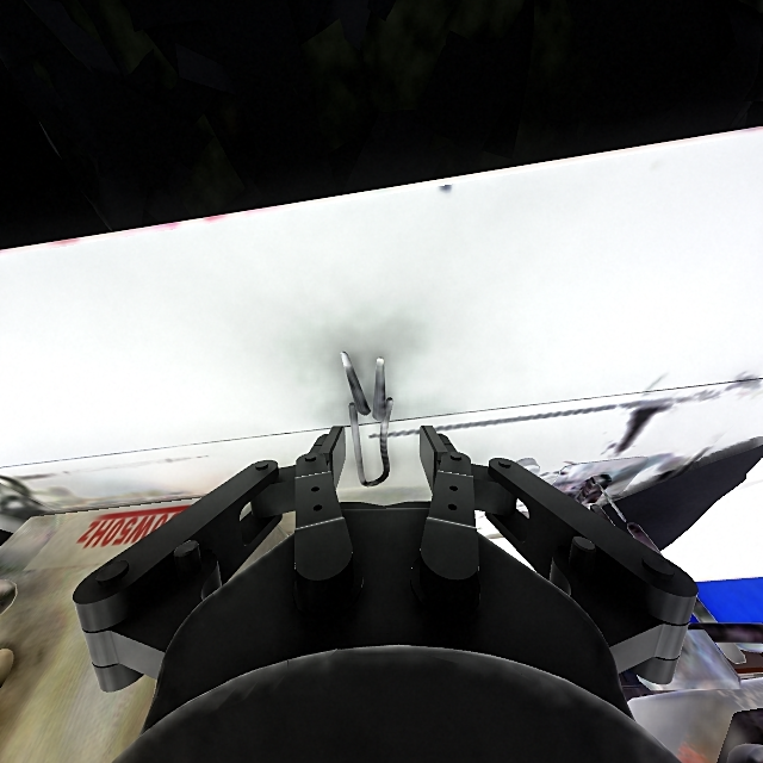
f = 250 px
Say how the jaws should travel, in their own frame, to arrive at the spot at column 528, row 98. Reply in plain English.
It's 6.6 in right, 12.8 in up and 8.0 in forward in the gripper's frame.
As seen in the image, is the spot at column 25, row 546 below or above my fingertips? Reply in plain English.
The spot at column 25, row 546 appears below the fingertips in the image.
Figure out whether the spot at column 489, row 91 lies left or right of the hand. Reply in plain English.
Looks like right.
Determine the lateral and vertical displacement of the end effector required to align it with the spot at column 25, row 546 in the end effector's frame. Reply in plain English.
The sideways and vertical offset from the gripper's axis to the spot at column 25, row 546 is 10.7 in left and 3.7 in down.
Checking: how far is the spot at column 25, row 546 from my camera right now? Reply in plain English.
About 7.5 in from the camera.
